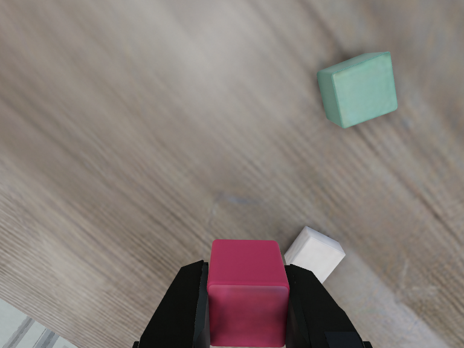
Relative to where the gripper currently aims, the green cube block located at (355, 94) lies 6 centimetres to the right and 7 centimetres up.
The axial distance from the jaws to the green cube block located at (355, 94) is 5 centimetres.
